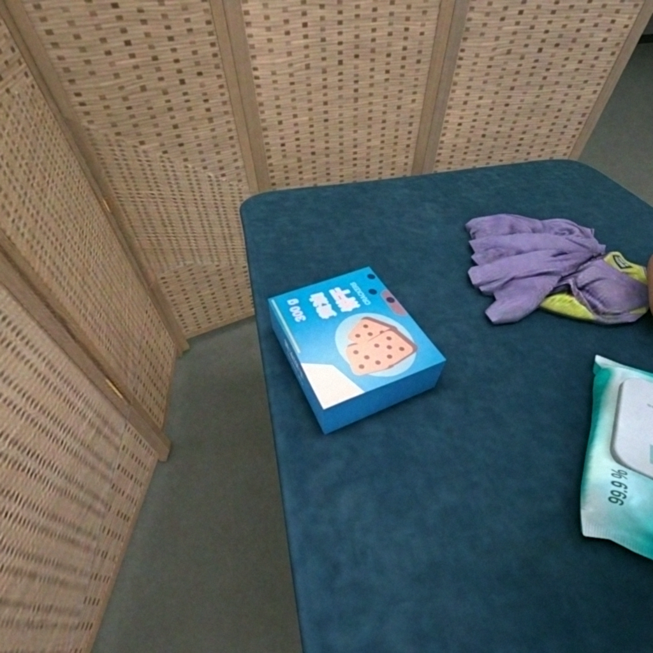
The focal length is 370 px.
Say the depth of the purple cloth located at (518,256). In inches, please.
Approx. 20.3 in

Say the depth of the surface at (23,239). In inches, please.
Approx. 23.8 in

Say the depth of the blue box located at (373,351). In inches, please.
Approx. 15.4 in

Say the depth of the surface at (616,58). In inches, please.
Approx. 39.0 in

